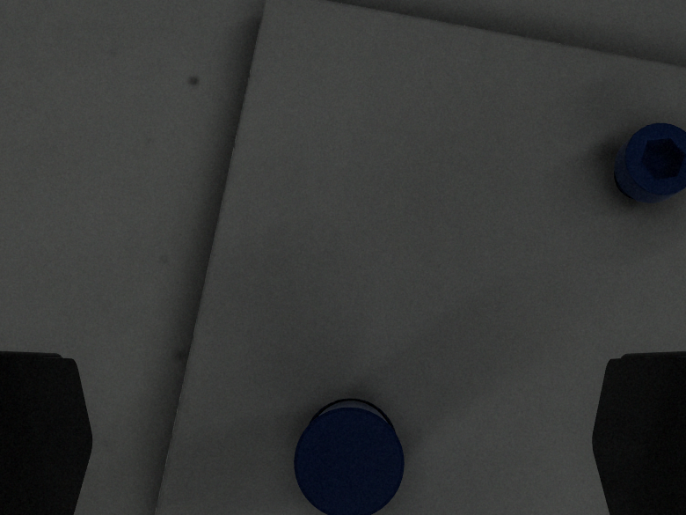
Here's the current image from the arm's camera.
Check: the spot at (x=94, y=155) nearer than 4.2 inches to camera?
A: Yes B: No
B
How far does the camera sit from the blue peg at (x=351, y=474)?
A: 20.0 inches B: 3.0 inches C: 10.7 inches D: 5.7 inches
D
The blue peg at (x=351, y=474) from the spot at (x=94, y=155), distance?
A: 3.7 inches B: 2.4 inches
A
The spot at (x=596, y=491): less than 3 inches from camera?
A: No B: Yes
A
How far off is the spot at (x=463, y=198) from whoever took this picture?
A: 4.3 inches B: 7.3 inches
B
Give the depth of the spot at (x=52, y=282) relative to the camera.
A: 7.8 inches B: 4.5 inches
A
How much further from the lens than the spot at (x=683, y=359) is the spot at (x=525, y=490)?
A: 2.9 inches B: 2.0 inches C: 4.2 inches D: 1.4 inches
C
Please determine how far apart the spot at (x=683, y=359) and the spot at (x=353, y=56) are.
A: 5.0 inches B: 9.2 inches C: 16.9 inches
A
